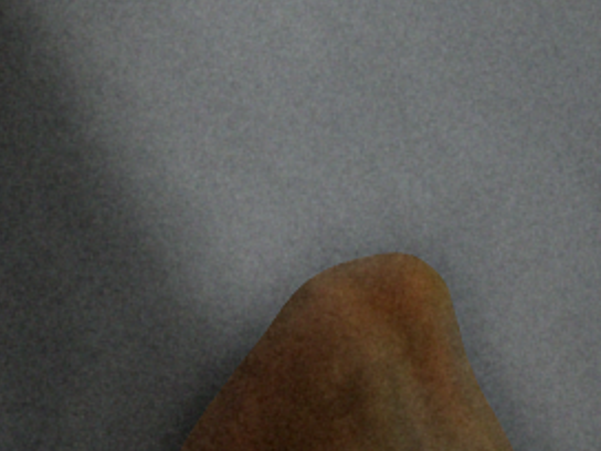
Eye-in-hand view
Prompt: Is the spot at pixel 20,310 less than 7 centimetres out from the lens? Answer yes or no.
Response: no

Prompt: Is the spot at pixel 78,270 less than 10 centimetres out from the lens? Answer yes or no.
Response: no

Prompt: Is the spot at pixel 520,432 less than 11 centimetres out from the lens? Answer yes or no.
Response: no

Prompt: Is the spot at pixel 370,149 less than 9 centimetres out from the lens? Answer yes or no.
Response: no

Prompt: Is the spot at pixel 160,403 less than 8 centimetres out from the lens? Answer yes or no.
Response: no

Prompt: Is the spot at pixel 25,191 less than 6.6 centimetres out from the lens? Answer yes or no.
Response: no

